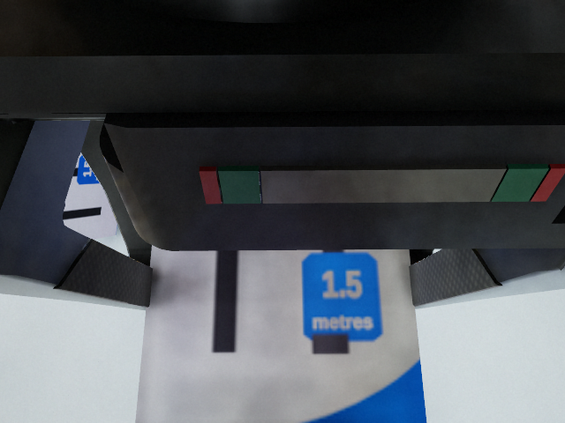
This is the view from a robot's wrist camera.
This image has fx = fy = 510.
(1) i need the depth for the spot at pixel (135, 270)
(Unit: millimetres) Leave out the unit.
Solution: 110
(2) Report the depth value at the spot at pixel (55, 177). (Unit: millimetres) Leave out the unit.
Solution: 78
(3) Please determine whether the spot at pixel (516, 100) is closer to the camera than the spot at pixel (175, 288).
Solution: Yep.
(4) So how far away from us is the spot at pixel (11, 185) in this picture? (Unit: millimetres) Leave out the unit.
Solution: 67
